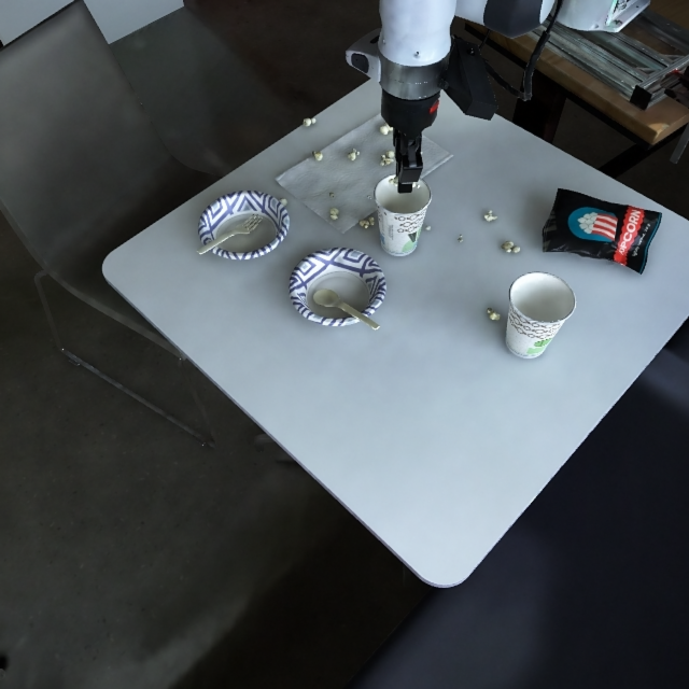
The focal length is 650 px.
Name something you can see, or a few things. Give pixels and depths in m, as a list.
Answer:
- paper cup [539,298]: 0.953 m
- paper bowl [323,265]: 1.054 m
- spoon [328,295]: 1.038 m
- black popcorn bag [582,236]: 1.049 m

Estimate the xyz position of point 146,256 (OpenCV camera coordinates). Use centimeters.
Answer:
(-33.0, -14.7, 109.5)

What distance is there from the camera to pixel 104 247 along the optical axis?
1533 millimetres

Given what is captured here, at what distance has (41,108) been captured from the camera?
1.371m

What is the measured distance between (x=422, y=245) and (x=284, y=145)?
35.1 cm

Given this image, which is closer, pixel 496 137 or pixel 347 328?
pixel 347 328

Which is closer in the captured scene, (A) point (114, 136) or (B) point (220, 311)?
(B) point (220, 311)

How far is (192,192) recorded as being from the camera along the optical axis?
1.613m

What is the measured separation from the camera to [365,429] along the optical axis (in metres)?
0.916

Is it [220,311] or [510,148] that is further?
[510,148]

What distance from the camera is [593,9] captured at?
4.335 feet

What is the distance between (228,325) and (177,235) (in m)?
0.217

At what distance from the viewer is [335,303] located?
101.1 cm

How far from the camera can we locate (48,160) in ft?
4.653

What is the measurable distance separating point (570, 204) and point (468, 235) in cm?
16.9

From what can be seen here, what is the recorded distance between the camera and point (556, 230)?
105.8cm

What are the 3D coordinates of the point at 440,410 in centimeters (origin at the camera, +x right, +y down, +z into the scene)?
(13.7, 9.4, 92.9)

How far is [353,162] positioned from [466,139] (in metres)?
0.222
